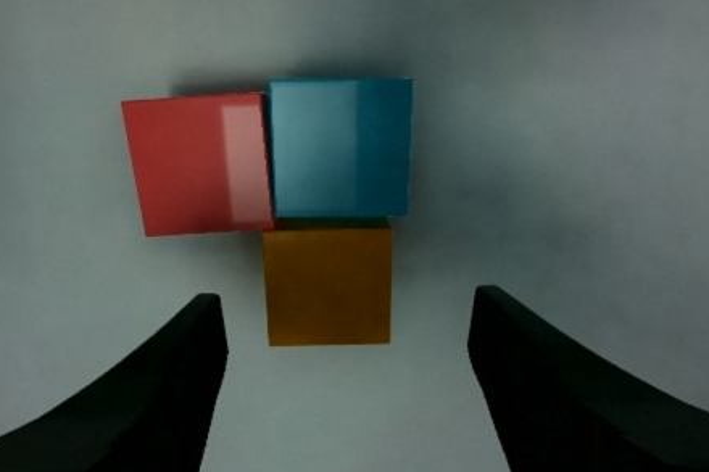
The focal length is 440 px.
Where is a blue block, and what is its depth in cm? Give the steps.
Pixel: (364, 165)
Endpoints: (341, 78), (341, 217)
Apparent size = 217 - 78 = 139 px
Real size: about 4.0 cm
Depth = focal length * real size / apparent size = 440 * 4.0 / 139 = 12.7 cm
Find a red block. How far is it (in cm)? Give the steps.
Pixel: (179, 190)
Endpoints: (195, 97), (203, 233)
Apparent size = sqrt((203 - 195)^2 + (233 - 97)^2) = 136 px
Real size: about 4.0 cm
Depth = focal length * real size / apparent size = 440 * 4.0 / 136 = 12.9 cm
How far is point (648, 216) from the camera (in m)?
0.176
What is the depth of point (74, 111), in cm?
16.4
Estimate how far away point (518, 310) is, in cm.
10.3
